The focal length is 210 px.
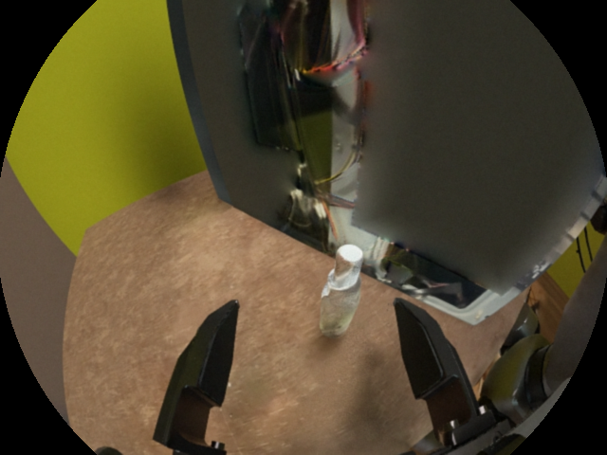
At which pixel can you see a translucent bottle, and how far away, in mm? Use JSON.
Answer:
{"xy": [344, 300], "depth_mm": 124}

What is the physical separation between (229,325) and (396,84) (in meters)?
0.157

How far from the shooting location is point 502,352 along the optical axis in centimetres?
21.9

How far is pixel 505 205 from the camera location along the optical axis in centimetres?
9.4

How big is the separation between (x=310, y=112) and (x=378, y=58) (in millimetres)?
68

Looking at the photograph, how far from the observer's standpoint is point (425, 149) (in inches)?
4.44

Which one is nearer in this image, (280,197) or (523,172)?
(523,172)

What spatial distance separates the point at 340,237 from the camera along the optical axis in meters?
0.224

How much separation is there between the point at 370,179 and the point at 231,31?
0.588ft

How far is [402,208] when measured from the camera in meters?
0.153

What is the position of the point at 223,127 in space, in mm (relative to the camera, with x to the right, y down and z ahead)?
(-94, -117, 217)

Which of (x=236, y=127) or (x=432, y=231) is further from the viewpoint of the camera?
(x=236, y=127)

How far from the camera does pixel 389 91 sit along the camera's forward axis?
0.336 feet

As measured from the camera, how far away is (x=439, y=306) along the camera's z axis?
19.3 centimetres

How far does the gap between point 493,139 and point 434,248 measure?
0.103 meters

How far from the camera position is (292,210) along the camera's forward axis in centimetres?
24.4

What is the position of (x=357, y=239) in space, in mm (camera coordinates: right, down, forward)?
(54, 12, 209)

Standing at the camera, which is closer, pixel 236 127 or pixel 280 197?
pixel 236 127
